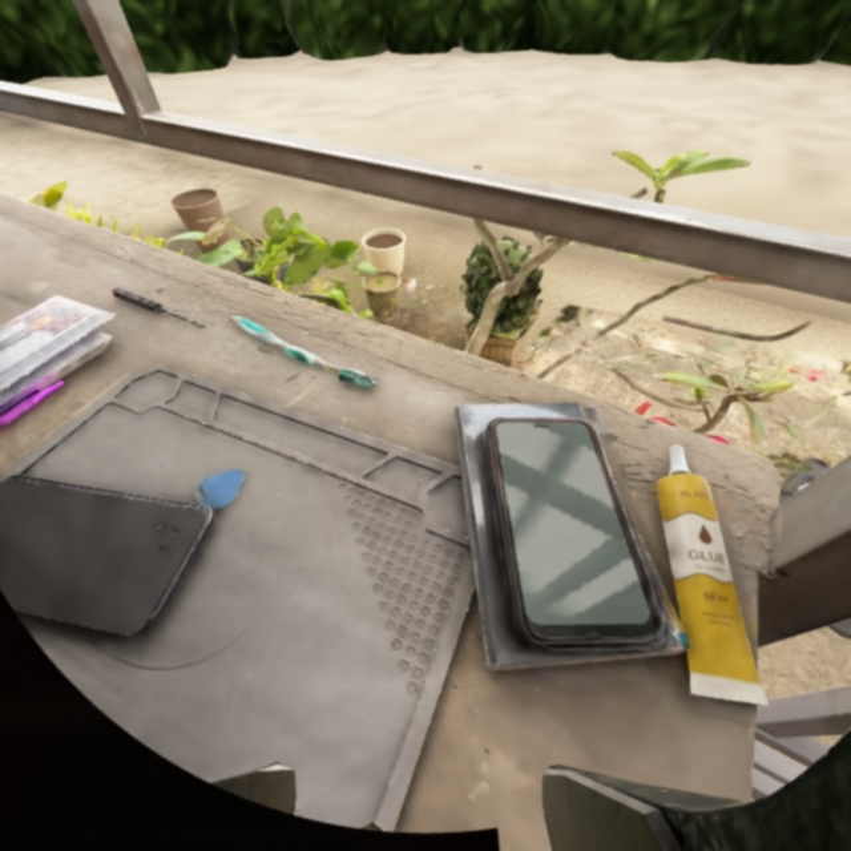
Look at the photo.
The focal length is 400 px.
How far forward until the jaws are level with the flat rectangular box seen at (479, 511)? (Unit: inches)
6.3 inches

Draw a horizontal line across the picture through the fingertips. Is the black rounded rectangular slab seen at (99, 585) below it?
No

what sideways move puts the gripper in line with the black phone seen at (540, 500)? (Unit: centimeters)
Right by 7.4 centimeters

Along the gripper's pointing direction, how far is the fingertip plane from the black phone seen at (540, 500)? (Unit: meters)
0.153 meters

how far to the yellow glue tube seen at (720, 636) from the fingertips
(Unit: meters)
0.198 meters

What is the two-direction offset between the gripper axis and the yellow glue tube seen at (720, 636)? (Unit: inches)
Right by 6.3 inches; down by 1.6 inches

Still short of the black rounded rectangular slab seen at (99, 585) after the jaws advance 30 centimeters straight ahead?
No

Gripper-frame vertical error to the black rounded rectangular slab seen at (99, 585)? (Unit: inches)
Down by 1.0 inches

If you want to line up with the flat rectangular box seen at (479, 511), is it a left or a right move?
Right

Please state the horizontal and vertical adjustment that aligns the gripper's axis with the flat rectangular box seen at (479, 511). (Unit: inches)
Right by 1.5 inches; up by 0.5 inches

